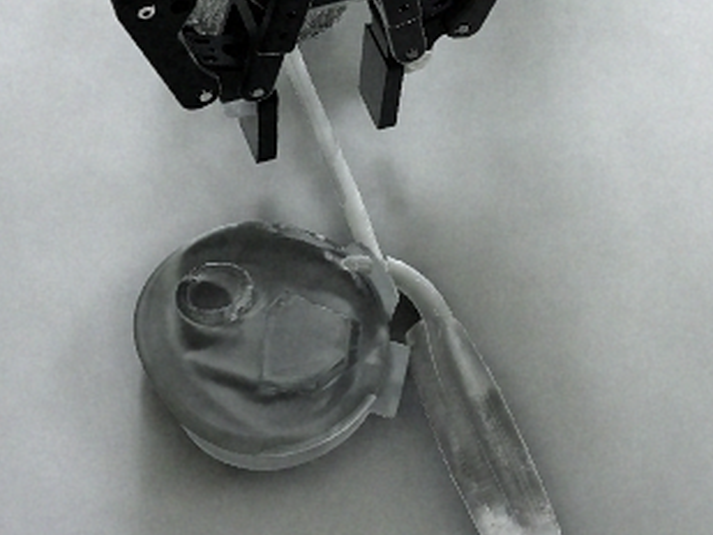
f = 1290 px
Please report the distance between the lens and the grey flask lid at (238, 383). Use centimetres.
around 42.1 cm
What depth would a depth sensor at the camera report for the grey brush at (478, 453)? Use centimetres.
around 40.4 cm
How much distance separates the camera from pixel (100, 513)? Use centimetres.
around 41.2 cm
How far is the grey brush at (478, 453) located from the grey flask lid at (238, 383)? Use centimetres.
around 8.0 cm
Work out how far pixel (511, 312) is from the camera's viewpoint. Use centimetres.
around 45.5 cm
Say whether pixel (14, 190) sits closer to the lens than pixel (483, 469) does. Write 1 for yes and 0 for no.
0
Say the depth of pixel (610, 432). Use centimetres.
around 43.3 cm
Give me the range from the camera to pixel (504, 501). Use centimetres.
around 39.6 cm
